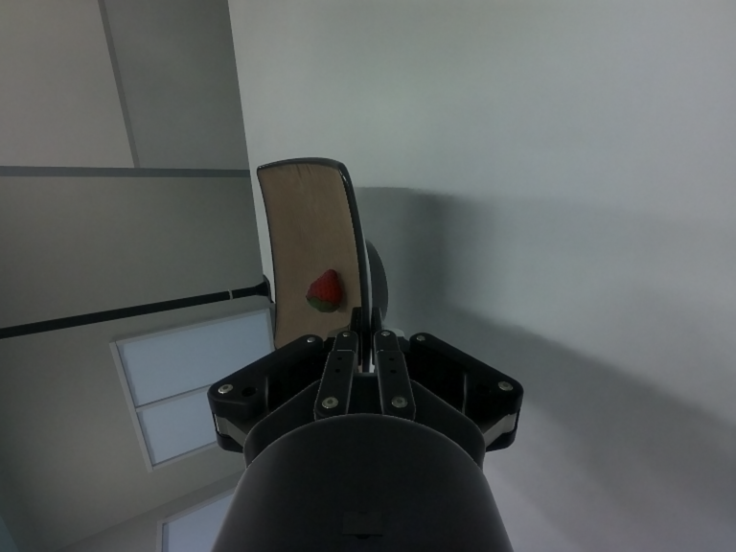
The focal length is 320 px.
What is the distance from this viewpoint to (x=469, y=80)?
23.1 cm

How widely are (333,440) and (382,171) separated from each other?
1.017ft

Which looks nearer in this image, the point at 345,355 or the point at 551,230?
the point at 345,355

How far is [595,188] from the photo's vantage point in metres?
0.173

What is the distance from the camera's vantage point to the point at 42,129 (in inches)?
40.20

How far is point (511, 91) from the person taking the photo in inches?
8.05

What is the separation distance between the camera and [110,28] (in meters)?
1.047

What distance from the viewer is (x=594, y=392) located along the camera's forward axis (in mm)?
192

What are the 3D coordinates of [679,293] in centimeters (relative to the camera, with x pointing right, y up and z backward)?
(14.6, -0.8, -15.0)

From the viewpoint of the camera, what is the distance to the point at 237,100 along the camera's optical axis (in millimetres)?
1268

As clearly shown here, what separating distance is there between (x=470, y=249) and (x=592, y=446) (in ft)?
0.493

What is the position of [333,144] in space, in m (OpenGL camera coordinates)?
(-0.046, 0.178, -0.436)

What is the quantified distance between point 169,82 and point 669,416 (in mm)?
1519

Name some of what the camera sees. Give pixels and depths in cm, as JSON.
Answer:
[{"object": "strawberry", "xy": [328, 300], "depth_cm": 27.2}]

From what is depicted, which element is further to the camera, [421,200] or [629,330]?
[421,200]

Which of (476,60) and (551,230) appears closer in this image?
(551,230)

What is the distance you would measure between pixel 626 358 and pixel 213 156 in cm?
142.5

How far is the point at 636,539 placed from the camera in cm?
18.5
